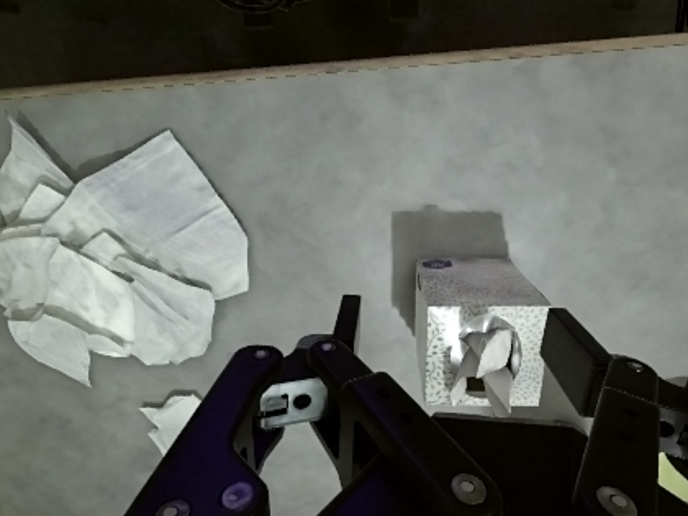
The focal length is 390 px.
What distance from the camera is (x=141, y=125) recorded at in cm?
46.0

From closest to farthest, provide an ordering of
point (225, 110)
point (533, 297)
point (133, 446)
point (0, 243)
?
point (533, 297) → point (225, 110) → point (0, 243) → point (133, 446)

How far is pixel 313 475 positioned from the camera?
0.610 meters

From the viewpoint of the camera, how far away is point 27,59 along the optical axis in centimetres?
119.0

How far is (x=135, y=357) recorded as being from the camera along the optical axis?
0.569m

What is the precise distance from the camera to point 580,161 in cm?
42.1

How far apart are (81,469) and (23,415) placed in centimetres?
11.9

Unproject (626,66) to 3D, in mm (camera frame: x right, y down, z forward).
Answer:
(295, -200, 385)

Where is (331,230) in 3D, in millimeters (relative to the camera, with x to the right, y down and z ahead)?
(-12, -34, 478)

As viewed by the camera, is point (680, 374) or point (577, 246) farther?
point (680, 374)

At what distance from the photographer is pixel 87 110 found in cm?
46.1

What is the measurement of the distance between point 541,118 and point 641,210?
162mm

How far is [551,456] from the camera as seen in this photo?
8.2 cm

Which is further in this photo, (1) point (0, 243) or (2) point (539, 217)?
(1) point (0, 243)

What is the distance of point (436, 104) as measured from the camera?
0.418m

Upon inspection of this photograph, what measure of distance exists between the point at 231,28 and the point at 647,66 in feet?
3.436

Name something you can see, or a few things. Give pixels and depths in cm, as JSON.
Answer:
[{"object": "white tissue", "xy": [179, 228], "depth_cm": 47.0}]

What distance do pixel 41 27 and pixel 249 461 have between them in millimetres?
1514
